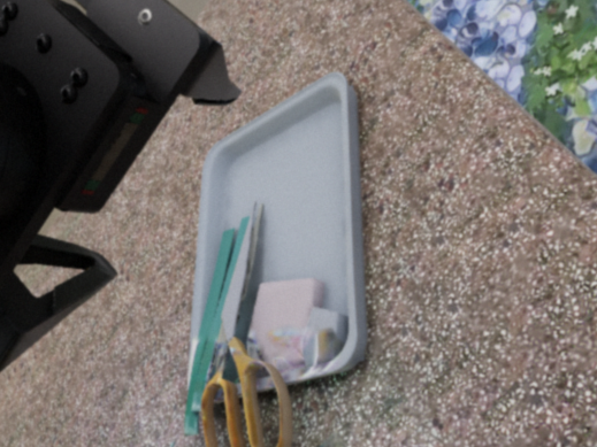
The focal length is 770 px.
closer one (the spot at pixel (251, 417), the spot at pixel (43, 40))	The spot at pixel (43, 40)
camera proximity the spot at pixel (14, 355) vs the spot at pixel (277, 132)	The spot at pixel (14, 355)
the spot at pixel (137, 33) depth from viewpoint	24.2 cm
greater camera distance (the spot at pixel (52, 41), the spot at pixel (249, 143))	The spot at pixel (249, 143)
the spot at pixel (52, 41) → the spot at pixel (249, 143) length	56.2 cm
